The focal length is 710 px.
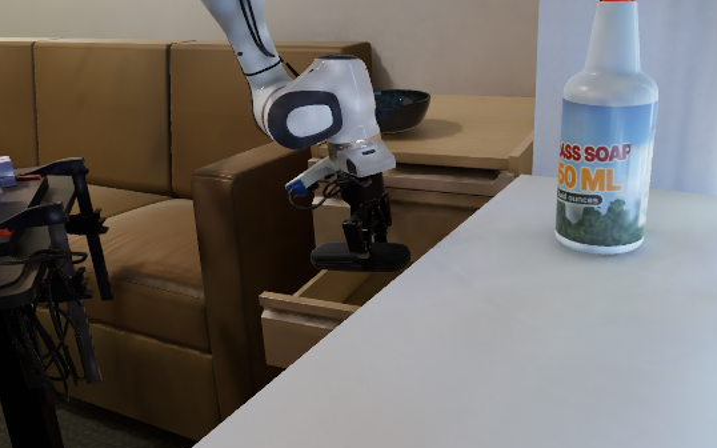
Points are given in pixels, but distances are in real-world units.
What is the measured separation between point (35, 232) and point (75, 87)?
1.439 meters

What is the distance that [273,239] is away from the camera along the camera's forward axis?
4.689 ft

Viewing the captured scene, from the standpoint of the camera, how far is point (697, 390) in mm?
462

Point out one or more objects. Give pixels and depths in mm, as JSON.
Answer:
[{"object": "black glasses case", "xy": [331, 258], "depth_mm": 1226}, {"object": "spray bottle", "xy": [589, 122], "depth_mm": 634}]

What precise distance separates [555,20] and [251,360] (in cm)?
89.1

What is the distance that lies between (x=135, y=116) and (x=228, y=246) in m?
0.958

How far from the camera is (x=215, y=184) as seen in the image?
1.320m

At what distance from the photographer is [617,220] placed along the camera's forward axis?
657 mm

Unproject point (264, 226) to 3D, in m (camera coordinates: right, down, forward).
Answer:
(-0.183, 0.004, 1.397)

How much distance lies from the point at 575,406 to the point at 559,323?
111 mm

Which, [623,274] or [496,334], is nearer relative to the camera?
[496,334]

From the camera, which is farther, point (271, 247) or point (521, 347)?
point (271, 247)

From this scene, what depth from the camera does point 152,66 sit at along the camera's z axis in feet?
6.829

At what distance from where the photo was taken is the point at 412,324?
0.565m

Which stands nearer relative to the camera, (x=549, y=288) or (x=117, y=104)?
(x=549, y=288)

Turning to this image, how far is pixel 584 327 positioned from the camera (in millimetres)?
547

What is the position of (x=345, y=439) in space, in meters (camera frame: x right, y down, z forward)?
(-0.008, 0.131, 0.434)

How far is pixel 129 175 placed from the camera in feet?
7.152
